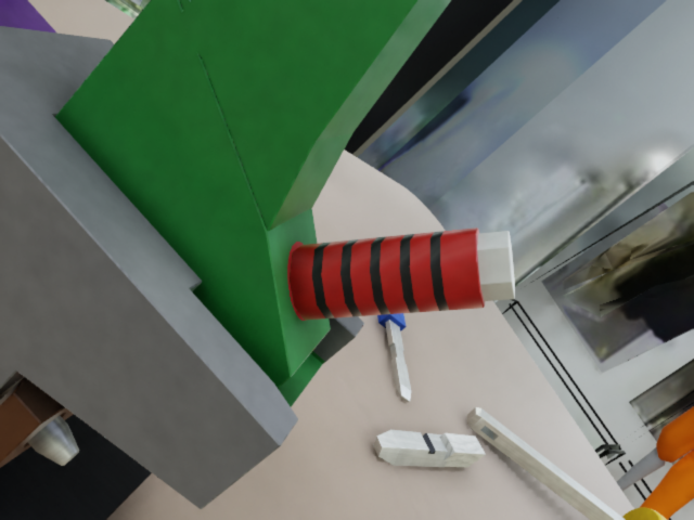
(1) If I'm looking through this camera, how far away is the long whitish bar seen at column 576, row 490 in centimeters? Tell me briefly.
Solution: Maybe 45.0 cm.
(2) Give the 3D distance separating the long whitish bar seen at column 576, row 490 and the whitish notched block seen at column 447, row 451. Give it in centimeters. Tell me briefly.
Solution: About 13.2 cm apart.
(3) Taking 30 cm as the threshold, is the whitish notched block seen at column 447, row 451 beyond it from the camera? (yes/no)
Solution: Yes
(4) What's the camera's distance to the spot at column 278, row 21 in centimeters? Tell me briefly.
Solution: 12.4 cm or so.
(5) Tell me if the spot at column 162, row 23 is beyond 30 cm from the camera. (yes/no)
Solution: No
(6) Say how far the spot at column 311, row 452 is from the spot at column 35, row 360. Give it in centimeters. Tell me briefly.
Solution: Roughly 18.3 cm.
